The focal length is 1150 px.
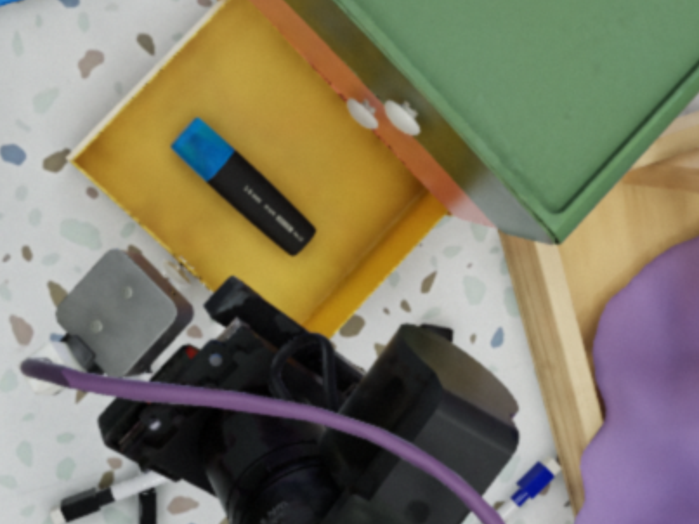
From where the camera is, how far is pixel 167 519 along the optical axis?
74.4 cm

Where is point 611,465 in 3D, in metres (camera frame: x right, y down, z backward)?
(0.171, 0.133, -0.751)

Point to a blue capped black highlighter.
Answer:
(269, 205)

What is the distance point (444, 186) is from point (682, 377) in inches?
8.96

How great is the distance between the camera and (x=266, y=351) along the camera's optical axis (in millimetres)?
508

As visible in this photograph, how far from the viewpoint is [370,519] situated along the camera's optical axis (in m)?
0.42

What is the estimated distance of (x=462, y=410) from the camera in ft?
1.34

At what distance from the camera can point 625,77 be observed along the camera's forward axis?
1.812 feet

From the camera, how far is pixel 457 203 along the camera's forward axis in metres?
0.66

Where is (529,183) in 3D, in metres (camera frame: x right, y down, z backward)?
(0.085, -0.037, -0.546)

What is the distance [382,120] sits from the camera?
635 millimetres

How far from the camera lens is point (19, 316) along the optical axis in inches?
27.67

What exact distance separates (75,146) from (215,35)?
11.0 centimetres

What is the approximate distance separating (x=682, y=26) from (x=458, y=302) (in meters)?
0.28

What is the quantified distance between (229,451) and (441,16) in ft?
0.71
